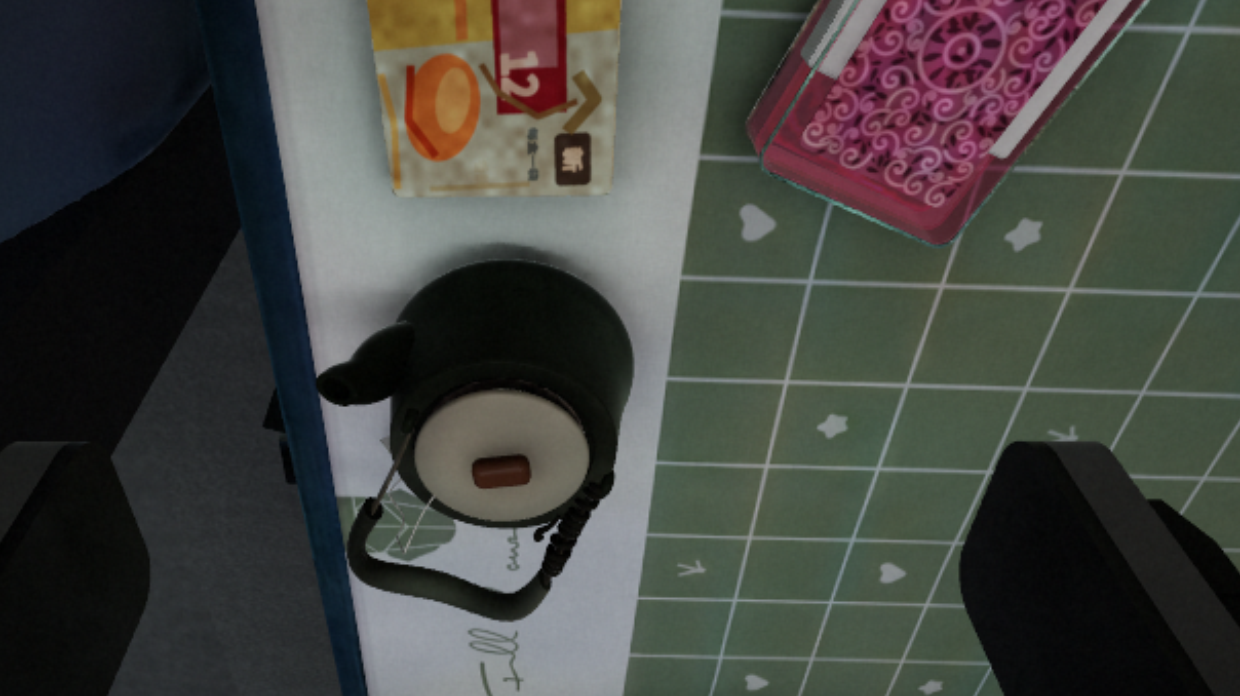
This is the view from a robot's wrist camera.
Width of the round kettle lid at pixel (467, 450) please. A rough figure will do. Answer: 6 cm.
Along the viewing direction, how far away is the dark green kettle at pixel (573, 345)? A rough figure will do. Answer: 31 cm.
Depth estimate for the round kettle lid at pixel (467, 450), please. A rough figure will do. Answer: 31 cm.
